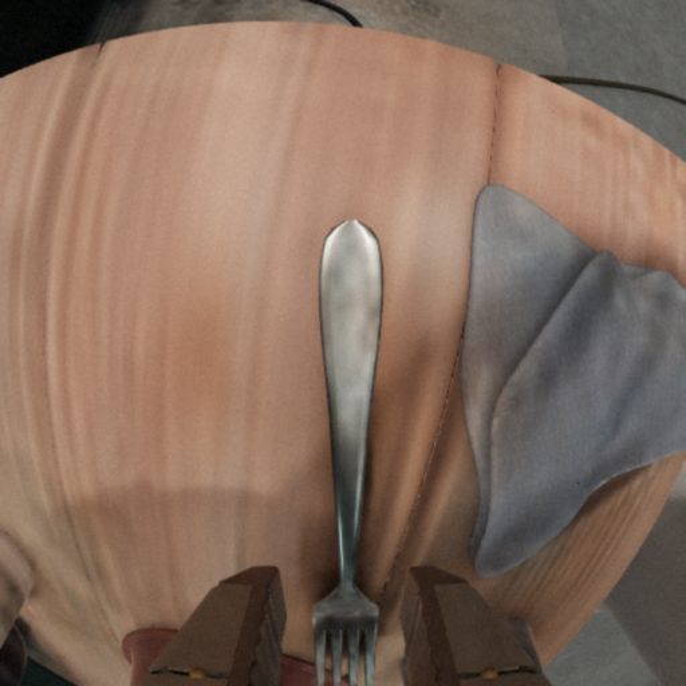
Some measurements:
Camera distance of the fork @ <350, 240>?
About 92 millimeters

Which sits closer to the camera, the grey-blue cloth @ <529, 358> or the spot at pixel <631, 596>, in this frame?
The grey-blue cloth @ <529, 358>

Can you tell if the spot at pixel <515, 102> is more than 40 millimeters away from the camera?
Yes

